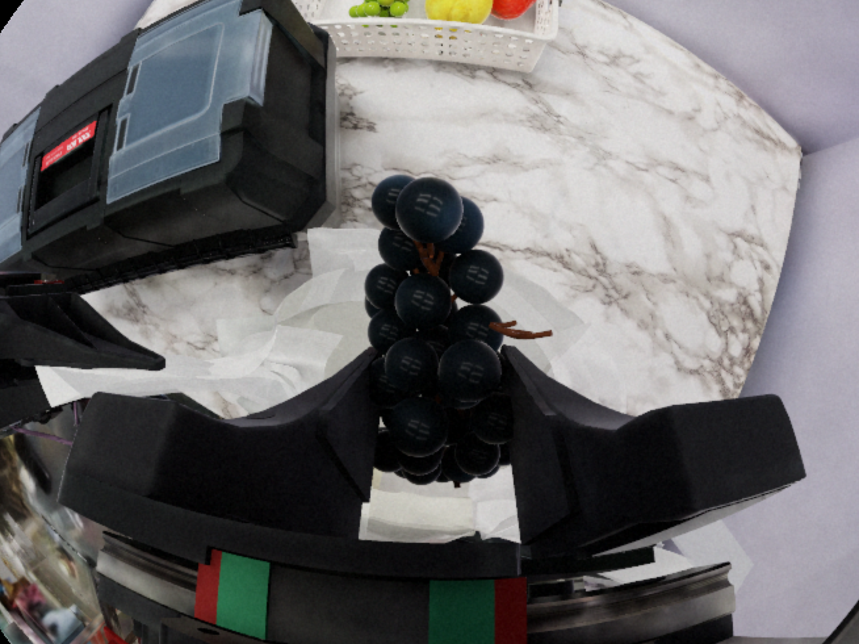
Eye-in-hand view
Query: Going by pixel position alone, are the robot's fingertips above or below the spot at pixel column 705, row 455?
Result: above
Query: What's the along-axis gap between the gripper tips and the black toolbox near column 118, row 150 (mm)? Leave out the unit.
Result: 110
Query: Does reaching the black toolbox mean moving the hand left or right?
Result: left
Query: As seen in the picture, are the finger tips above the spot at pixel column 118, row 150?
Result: no
